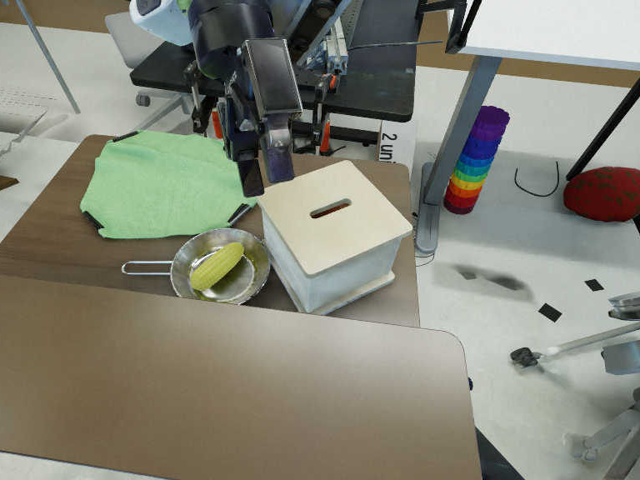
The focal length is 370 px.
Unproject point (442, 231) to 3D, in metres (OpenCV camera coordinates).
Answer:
(0.490, -0.035, 1.528)

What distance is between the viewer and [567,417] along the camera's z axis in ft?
3.634

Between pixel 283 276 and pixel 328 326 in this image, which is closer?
pixel 328 326

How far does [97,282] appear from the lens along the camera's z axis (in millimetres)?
510

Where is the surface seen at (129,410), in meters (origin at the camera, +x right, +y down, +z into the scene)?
(-0.156, 0.139, 0.296)

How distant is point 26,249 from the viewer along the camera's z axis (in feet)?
1.765

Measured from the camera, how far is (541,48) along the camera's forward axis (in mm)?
976

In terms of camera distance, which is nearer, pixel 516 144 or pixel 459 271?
pixel 459 271

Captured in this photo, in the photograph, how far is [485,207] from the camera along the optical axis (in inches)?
63.78

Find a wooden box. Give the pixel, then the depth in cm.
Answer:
[361, 254], 43.1 cm

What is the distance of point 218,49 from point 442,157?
1.199 m

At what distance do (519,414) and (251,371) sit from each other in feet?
3.547

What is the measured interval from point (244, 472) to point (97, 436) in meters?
0.120

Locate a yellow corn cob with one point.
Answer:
(212,270)

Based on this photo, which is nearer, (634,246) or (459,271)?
(459,271)

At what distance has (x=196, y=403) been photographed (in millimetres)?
303

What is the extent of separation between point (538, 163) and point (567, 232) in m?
0.422

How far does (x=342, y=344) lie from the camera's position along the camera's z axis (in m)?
0.342

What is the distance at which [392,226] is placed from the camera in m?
0.457
